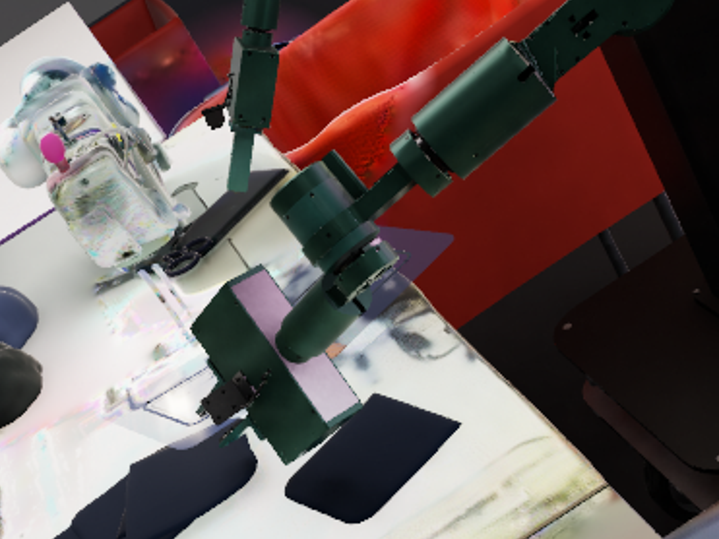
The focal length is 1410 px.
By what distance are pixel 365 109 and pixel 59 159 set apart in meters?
0.632

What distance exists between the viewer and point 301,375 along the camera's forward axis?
3.815ft

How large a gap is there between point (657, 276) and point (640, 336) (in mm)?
128

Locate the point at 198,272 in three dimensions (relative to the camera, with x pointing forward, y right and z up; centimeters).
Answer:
(174.2, -19.9, -0.3)

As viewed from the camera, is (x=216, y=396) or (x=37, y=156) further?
(x=37, y=156)

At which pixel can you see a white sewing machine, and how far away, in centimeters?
[113,196], 148.7 centimeters

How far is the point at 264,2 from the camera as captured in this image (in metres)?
1.664

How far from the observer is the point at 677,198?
1.757 metres

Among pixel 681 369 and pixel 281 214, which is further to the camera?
pixel 681 369

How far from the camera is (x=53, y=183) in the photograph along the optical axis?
147.7cm

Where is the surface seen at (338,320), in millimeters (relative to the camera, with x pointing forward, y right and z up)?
(1097, -17, -40)

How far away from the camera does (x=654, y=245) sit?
2773 mm

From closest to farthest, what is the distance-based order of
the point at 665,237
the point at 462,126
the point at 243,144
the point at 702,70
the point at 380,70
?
the point at 462,126
the point at 702,70
the point at 243,144
the point at 380,70
the point at 665,237

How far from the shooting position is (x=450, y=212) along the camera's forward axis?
81.97 inches

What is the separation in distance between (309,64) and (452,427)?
1.283m

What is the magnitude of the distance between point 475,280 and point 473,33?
0.501m

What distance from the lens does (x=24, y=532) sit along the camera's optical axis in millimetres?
1428

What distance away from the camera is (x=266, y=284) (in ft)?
3.907
